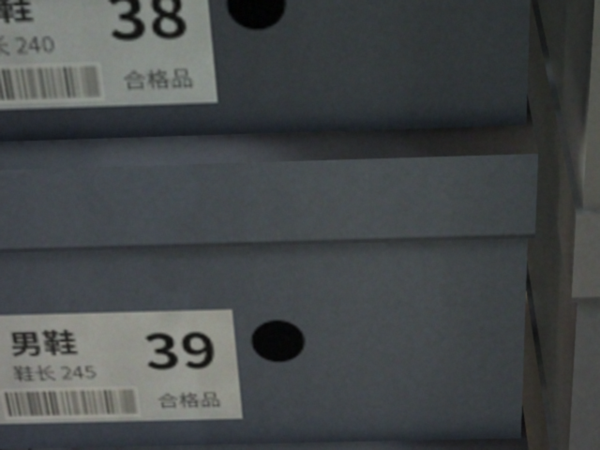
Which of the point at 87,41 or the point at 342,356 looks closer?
the point at 87,41

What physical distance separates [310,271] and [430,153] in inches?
2.20

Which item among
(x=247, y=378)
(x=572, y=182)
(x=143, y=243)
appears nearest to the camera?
(x=572, y=182)

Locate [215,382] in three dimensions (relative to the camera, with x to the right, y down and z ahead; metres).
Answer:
(-0.028, 0.051, 0.517)

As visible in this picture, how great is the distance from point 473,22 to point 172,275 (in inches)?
4.79

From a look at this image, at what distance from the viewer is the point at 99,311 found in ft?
1.65

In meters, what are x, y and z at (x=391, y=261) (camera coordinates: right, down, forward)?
(0.028, 0.011, 0.488)

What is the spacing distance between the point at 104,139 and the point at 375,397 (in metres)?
0.12

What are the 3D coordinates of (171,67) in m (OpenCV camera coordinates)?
(-0.038, -0.047, 0.468)

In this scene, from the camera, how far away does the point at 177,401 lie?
0.52 meters

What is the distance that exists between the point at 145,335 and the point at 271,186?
2.82 inches

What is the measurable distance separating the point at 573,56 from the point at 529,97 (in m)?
0.14

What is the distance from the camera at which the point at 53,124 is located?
0.48 meters

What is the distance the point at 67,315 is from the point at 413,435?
0.399 ft

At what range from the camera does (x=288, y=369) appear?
1.684ft

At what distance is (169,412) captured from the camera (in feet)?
1.72

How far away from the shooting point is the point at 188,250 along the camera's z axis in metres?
0.49

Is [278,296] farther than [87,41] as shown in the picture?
Yes

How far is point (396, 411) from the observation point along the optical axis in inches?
20.55

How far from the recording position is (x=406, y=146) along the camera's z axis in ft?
1.54

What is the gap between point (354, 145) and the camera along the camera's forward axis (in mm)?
471

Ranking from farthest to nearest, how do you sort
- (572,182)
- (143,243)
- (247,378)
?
(247,378) > (143,243) > (572,182)
